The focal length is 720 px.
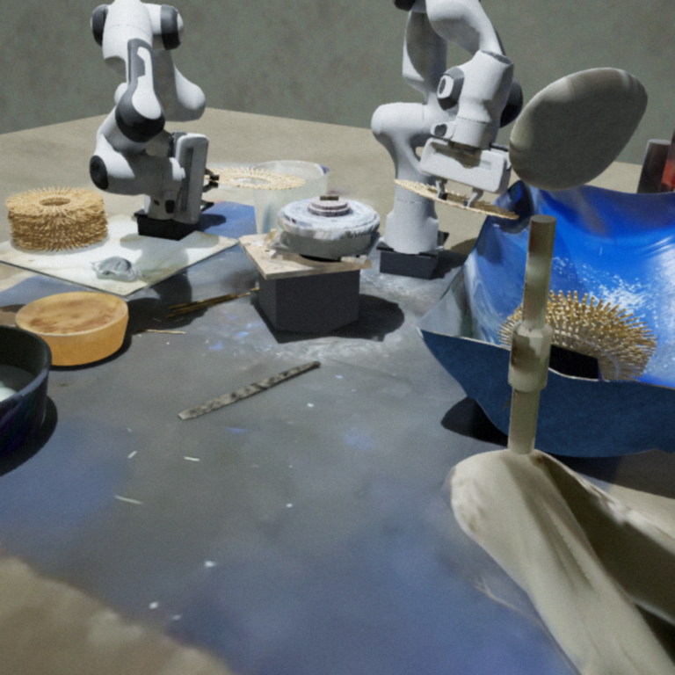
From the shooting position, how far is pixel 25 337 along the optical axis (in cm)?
137.6

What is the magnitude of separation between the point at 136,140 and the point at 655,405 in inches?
43.64

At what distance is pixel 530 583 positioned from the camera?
970 mm

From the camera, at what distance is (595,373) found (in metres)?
1.25

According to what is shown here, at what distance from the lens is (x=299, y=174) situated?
2.24 metres

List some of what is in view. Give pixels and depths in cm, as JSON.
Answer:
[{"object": "long knife", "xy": [230, 396], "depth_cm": 140.2}, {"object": "flat board", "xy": [298, 266], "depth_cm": 159.1}, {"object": "wooden bowl", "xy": [58, 317], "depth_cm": 154.5}, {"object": "fan", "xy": [519, 506], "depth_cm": 104.5}, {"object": "round mottled grey disc", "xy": [331, 228], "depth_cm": 155.0}]

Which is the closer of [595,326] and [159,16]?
[595,326]

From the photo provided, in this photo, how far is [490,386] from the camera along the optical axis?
1.28 metres

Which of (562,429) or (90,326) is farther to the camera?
(90,326)

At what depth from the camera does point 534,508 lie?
1.04 meters

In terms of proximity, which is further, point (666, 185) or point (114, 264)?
point (114, 264)

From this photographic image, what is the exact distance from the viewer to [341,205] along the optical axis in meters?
1.60

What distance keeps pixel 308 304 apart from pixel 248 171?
1.404 ft

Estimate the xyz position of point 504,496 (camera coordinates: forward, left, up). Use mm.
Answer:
(1059, -247, -234)

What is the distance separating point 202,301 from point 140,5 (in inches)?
27.44

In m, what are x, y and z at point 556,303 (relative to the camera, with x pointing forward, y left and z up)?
(1.291, -0.394, 0.061)

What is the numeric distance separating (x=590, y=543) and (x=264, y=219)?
140.8 centimetres

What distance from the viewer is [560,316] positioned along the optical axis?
1.24 metres
